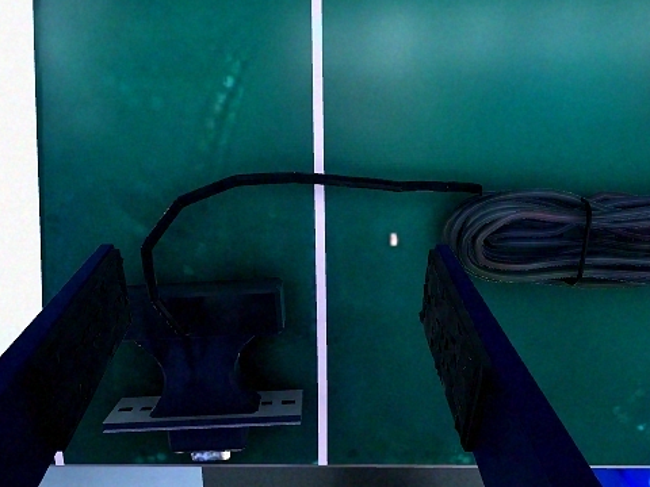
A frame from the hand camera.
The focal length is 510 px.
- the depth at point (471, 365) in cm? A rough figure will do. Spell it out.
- Eleven centimetres
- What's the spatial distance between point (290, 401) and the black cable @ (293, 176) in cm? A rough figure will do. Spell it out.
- Eleven centimetres
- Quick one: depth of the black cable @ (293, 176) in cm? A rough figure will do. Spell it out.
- Seventeen centimetres
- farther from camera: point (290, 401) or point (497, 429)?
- Point (290, 401)
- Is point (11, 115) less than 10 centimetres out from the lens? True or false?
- False
